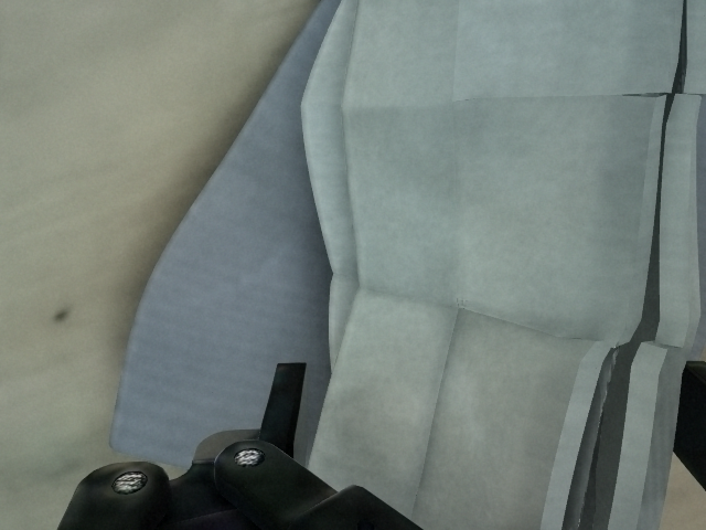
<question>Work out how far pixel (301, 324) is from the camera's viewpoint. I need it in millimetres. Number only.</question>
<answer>196</answer>
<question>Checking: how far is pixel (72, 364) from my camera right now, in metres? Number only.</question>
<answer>0.24</answer>
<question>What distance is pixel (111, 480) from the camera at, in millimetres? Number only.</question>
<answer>102</answer>
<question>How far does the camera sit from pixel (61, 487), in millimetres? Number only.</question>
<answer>250</answer>
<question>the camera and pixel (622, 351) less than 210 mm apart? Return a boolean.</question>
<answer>true</answer>
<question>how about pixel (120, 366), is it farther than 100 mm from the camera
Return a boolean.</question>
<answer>true</answer>
